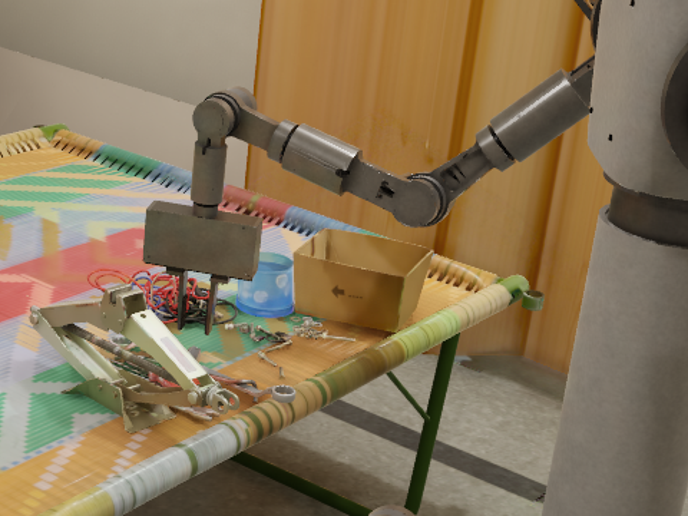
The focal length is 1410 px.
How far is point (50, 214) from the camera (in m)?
2.642
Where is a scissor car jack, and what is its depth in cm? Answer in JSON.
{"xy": [112, 383], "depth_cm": 194.9}
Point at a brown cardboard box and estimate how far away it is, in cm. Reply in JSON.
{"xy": [349, 271], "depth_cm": 223.4}
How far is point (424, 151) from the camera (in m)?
3.157
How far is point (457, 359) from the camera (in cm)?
329.0
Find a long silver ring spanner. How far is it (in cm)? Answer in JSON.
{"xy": [287, 390], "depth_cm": 196.1}
